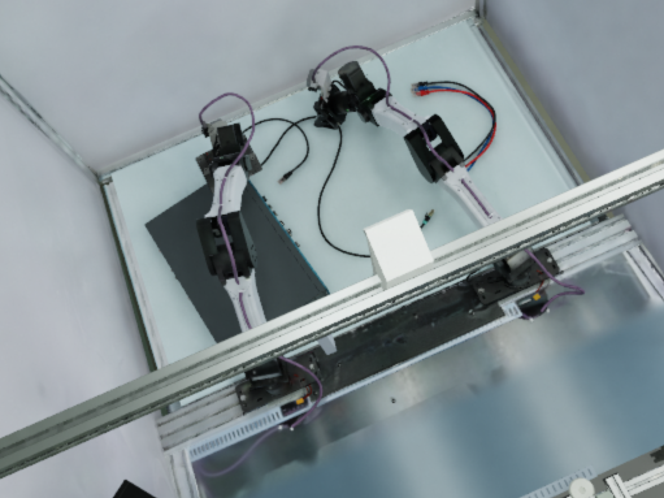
Question: What's the camera's distance to the spot at (649, 398), in m?
Answer: About 1.52 m from the camera.

Question: What's the camera's distance to the spot at (213, 414), in m?
Answer: About 1.68 m from the camera.

Question: What's the camera's distance to the spot at (247, 246), in m?
Answer: About 1.42 m from the camera.

Question: What's the camera's distance to the spot at (237, 189), in m?
Answer: About 1.52 m from the camera.

Question: What's the camera's distance to the spot at (326, 78), in m?
Answer: About 1.79 m from the camera.

Question: What's the camera's distance to the spot at (612, 366), in m?
Answer: About 1.56 m from the camera.

Question: The spot at (320, 113) — depth, in m?
Answer: I'd estimate 1.83 m.

Question: The spot at (247, 246) from the spot at (326, 78), distance, in m?
Answer: That's roughly 0.58 m.

